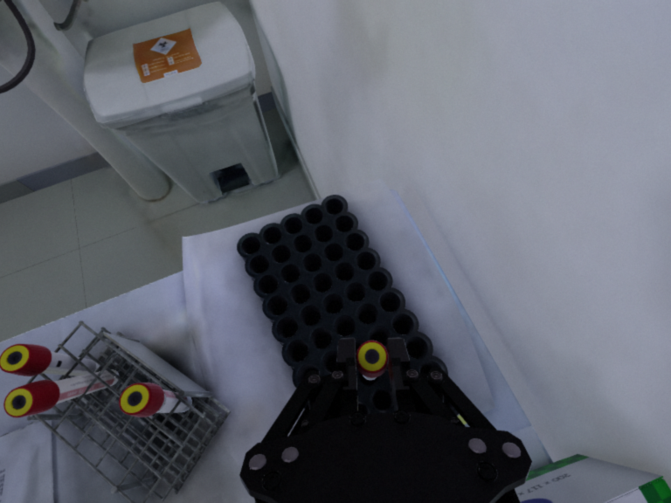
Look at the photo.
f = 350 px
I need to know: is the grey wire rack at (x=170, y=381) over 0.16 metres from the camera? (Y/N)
Y
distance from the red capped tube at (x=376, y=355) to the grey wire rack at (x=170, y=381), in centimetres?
approx. 13.8 centimetres
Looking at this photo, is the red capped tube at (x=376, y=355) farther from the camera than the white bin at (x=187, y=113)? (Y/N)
N
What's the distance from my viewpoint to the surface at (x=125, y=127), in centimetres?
approx. 84.6 centimetres
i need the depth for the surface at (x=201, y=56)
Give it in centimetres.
approx. 84.8 centimetres
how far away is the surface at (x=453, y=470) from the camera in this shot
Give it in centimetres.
approx. 10.4 centimetres
